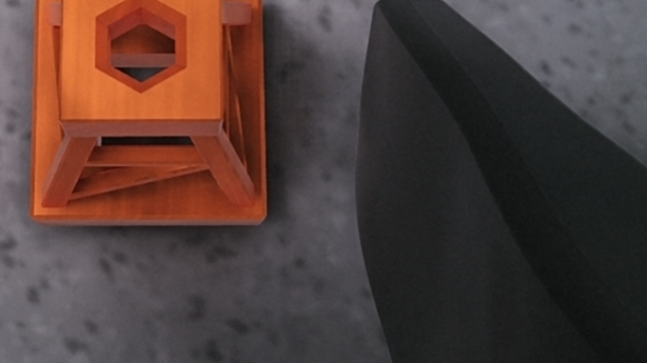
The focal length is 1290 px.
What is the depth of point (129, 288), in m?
0.17
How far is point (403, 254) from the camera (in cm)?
10.8
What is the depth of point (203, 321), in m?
0.17
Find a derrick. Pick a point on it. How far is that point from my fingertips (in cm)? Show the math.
Where the fingertips would meet: pixel (148, 77), depth ≈ 12.4 cm
Derrick: pixel (206, 21), depth ≈ 13.6 cm
Forward = object depth - fingertip depth = 13.6 - 12.4 = 1.2 cm
Right of the fingertips ≈ 0.6 cm
Down from the fingertips ≈ -0.5 cm
Distance = √(forward² + right² + down²) = √(1.2² + 0.6² + (-0.5)²) = 1.4 cm
